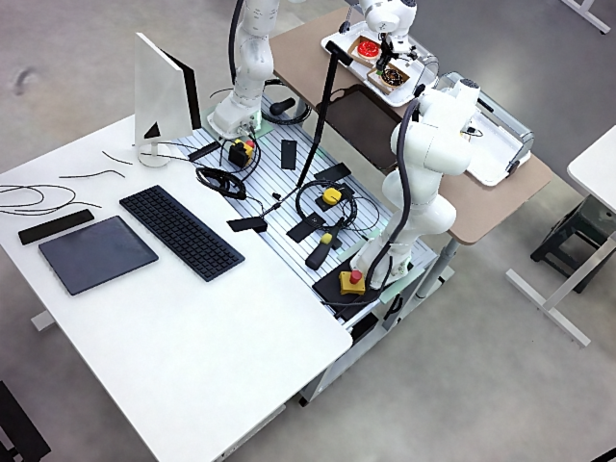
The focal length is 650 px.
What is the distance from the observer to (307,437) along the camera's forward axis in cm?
270.0

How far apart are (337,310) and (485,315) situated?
4.345 ft

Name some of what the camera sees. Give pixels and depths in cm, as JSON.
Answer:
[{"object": "keyboard", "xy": [175, 230], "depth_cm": 217.0}, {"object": "stool", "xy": [599, 228], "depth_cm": 315.0}, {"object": "monitor", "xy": [177, 114], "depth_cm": 215.8}, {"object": "black rectangular bar", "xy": [25, 239], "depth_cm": 205.6}, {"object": "stop switch", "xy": [237, 153], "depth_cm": 241.0}, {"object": "enabling grip", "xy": [332, 239], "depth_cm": 231.6}]

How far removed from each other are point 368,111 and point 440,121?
0.845 metres

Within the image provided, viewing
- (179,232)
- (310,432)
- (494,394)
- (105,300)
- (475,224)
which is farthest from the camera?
(494,394)

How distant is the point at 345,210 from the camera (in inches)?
96.19

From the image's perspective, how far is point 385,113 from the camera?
2.588m

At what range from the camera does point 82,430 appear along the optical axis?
2543 millimetres

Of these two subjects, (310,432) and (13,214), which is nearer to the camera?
(13,214)

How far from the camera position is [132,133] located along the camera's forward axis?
94.46 inches

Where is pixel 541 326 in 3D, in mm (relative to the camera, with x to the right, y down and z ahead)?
(1170, 480, 3249)

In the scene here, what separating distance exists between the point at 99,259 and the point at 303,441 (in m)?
1.193

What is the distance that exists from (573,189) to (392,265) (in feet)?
7.032

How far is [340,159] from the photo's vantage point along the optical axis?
3.638m

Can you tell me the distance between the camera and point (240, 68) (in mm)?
2385

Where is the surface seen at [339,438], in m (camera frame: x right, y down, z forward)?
(0.131, 0.872, 2.724)

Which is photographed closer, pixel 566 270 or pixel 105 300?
pixel 105 300

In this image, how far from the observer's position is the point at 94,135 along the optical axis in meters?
2.360
